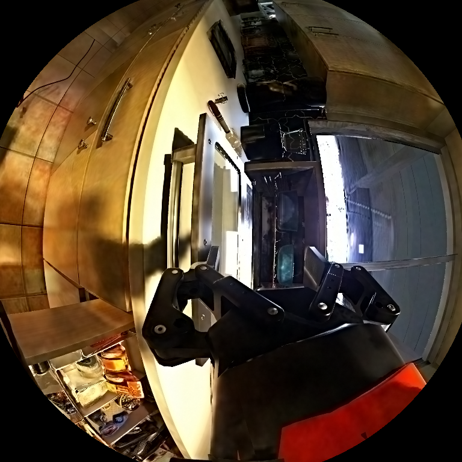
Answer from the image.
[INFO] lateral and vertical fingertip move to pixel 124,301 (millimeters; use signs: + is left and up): [192, -95]
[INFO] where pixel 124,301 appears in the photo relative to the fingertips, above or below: below
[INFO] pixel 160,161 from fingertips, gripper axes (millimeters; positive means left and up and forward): [133, 97, 85]
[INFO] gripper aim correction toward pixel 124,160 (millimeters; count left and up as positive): [205, 108]
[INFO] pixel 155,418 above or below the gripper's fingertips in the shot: below
